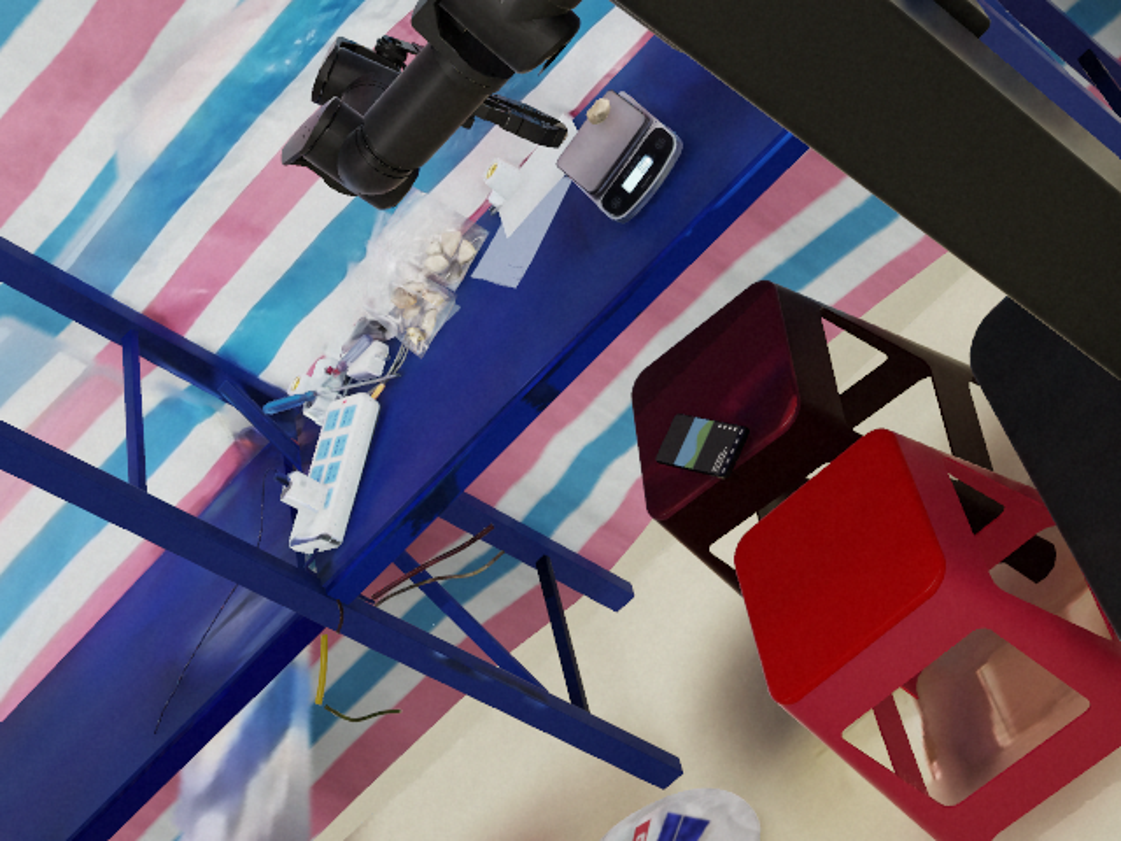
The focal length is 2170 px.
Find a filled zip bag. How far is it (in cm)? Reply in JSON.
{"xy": [442, 237], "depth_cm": 306.1}
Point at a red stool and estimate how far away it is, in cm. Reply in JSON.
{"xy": [874, 594], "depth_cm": 251.5}
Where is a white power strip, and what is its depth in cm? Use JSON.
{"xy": [326, 528], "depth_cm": 296.3}
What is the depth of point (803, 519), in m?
2.669
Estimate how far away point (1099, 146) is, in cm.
223.5
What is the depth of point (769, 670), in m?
2.593
